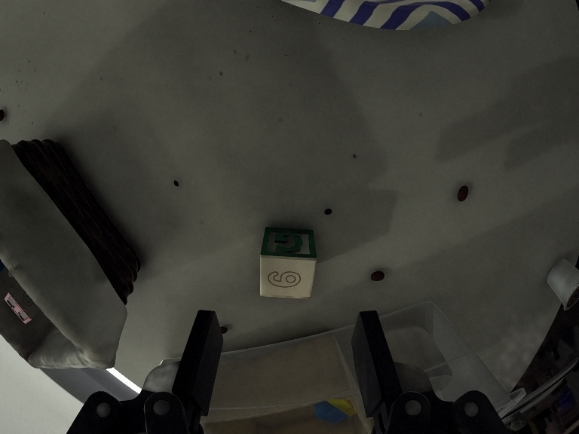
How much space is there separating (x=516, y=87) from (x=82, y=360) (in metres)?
0.321

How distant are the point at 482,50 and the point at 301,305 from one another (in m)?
0.218

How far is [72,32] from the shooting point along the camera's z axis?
0.306 ft

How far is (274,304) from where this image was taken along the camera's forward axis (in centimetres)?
18.7

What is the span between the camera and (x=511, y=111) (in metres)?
0.117

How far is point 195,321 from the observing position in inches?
3.38

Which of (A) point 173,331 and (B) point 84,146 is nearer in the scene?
(B) point 84,146

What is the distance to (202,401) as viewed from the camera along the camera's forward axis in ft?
0.221

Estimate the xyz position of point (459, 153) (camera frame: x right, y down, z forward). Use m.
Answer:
(0.106, -0.040, 0.133)

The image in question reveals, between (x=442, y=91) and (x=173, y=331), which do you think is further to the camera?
(x=173, y=331)

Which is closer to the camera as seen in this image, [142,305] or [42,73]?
[42,73]

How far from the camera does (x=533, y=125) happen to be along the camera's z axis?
0.119 m

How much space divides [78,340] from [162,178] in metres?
0.105

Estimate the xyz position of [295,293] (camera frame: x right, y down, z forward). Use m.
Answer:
(0.004, 0.043, 0.142)

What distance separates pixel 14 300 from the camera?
0.110 m

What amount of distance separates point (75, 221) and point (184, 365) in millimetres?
118

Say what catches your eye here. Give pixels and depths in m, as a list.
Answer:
- small block (283,258): 0.131 m
- white coffee pod (567,292): 0.150 m

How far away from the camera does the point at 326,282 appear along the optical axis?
6.97 inches
